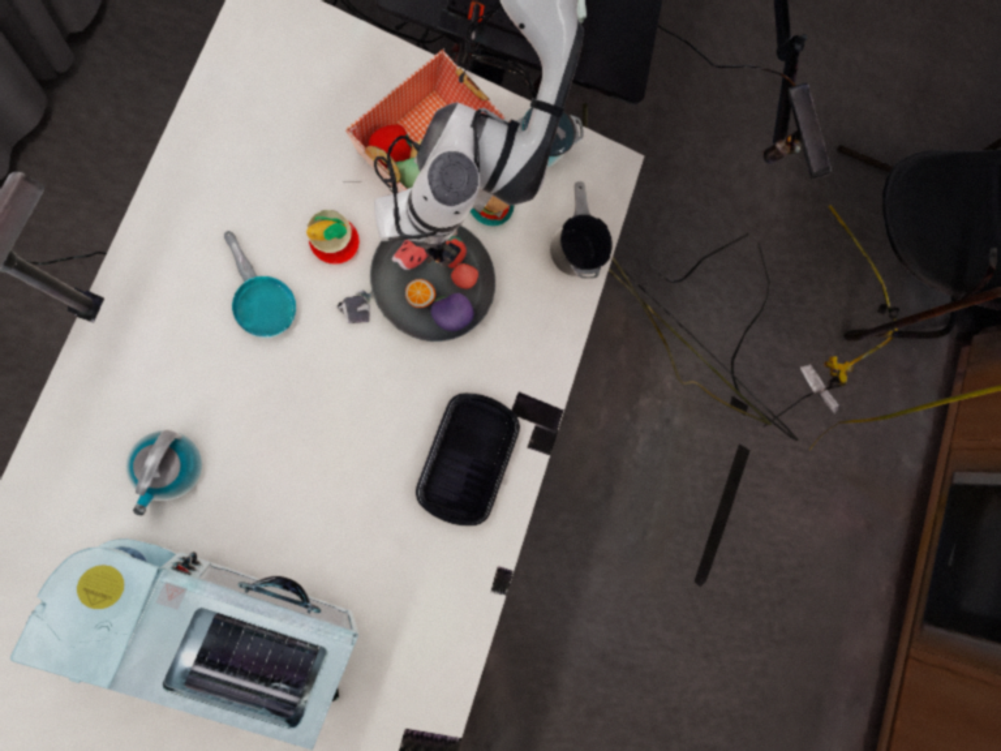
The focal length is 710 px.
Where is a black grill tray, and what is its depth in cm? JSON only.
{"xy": [443, 488], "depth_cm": 138.1}
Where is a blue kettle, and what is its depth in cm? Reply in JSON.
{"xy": [184, 479], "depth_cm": 120.6}
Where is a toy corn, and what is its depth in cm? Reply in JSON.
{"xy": [316, 232], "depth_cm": 131.0}
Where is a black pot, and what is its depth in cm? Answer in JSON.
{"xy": [585, 234], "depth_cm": 151.8}
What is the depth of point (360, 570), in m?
1.33
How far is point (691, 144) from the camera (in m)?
2.52
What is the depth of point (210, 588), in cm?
106.9
